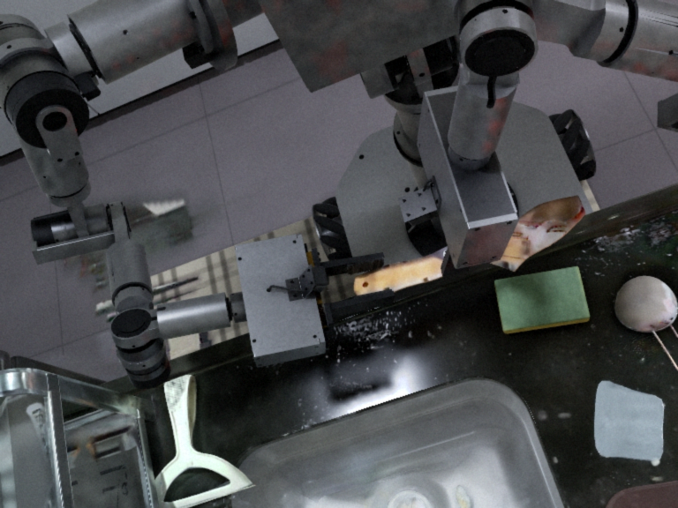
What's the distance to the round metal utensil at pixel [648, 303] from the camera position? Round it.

approximately 0.8 m

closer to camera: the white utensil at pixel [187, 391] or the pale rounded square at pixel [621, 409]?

the pale rounded square

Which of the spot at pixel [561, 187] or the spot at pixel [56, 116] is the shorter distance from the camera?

the spot at pixel [56, 116]

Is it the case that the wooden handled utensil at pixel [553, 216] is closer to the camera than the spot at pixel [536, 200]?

yes

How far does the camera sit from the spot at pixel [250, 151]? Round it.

approximately 2.1 m

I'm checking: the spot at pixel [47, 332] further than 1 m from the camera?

yes

